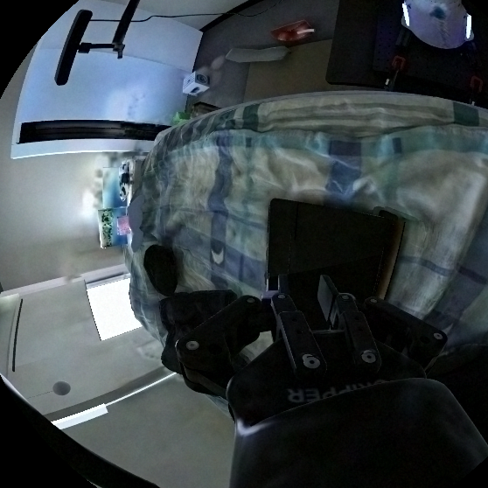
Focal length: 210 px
**how far left-right is the spot at pixel column 419, row 275 relative to the hand
(Unit: centimeters)**
Roughly 19.7 centimetres to the right.

**Which of the two, the spot at pixel column 254, row 270 or the spot at pixel column 423, row 137, is closer to the fingers of the gripper?**
The spot at pixel column 423, row 137 — that one's closer.

**How much approach distance remains between the fingertips and the spot at pixel column 419, row 275? (Unit: centimeters)**
Roughly 8.6 centimetres.

